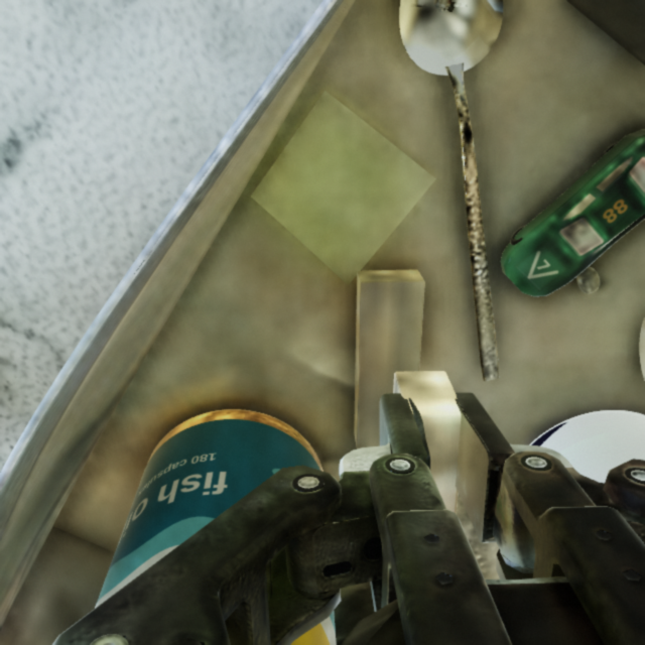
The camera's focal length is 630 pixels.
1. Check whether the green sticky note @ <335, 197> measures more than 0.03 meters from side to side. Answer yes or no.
Yes.
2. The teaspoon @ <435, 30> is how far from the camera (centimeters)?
Roughly 22 centimeters from the viewpoint.
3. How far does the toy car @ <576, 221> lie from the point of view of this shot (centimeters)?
It's 23 centimeters away.
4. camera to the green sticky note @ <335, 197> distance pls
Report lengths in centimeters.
Around 24 centimeters.
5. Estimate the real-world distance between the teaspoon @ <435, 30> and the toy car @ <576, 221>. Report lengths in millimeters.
It comes to 84 millimeters.
